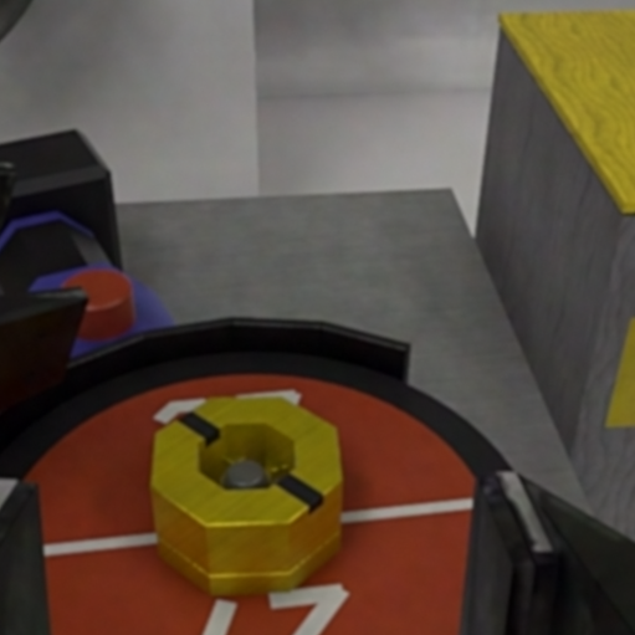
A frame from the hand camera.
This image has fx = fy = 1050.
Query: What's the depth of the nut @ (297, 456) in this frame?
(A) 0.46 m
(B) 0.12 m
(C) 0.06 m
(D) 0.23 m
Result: (D) 0.23 m
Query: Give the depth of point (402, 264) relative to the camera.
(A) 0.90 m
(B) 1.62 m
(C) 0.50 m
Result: (C) 0.50 m
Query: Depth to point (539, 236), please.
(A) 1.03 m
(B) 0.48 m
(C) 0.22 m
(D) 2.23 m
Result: (B) 0.48 m
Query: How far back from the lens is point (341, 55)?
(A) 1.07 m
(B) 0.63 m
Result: (A) 1.07 m
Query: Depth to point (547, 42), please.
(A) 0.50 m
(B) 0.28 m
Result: (A) 0.50 m
